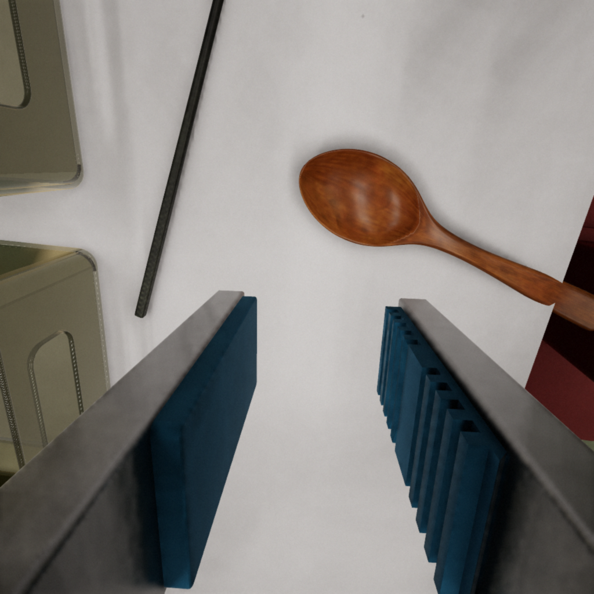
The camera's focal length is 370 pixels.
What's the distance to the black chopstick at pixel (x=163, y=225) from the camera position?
8 inches
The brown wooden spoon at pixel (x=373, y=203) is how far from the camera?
8 inches
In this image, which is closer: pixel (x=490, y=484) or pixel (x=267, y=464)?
pixel (x=490, y=484)
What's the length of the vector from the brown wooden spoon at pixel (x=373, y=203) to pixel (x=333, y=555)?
11 inches
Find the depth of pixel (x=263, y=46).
7 inches
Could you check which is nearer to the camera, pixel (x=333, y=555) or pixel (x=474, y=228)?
pixel (x=474, y=228)
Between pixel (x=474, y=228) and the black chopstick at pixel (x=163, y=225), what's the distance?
7 inches
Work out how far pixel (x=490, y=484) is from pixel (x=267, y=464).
10 inches
